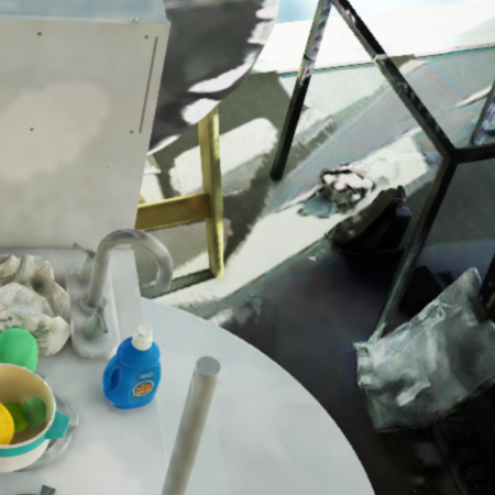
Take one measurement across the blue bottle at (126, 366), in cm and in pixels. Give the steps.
Physical size ≈ 6.7 cm
Edge pixels: (105, 366), (160, 366)
Apparent size = 160 - 105 = 55 px
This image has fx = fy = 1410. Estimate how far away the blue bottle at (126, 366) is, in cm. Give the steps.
Depth = focal length × physical size / apparent size = 1410 × 6.7 / 55 = 171.8 cm
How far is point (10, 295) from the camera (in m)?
1.811
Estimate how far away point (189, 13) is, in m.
2.779
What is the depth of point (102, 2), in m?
1.685
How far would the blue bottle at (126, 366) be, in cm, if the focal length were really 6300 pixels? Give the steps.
Depth = focal length × physical size / apparent size = 6300 × 6.7 / 55 = 767.5 cm
